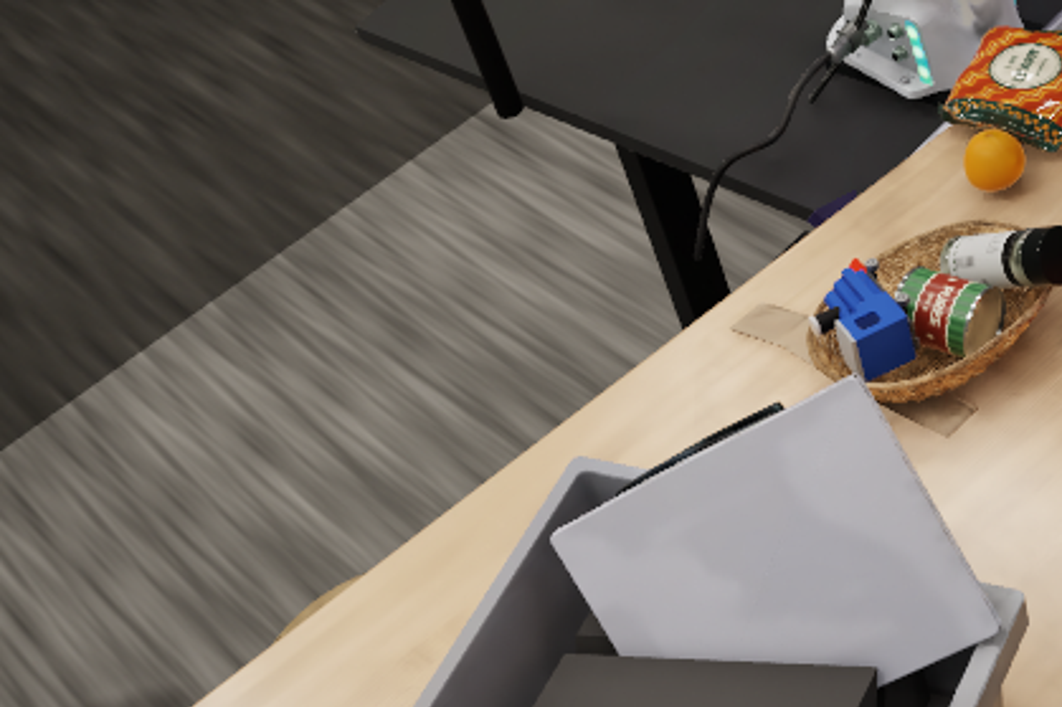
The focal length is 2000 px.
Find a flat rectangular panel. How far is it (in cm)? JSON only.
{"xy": [748, 576], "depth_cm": 138.5}
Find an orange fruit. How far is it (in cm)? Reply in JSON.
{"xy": [1002, 165], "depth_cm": 181.7}
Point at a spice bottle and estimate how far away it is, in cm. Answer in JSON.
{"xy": [982, 262], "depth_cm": 168.2}
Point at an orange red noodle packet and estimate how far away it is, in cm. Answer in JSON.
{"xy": [1022, 69], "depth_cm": 190.6}
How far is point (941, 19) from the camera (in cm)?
209.2
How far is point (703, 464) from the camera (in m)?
1.38
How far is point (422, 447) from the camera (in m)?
3.33
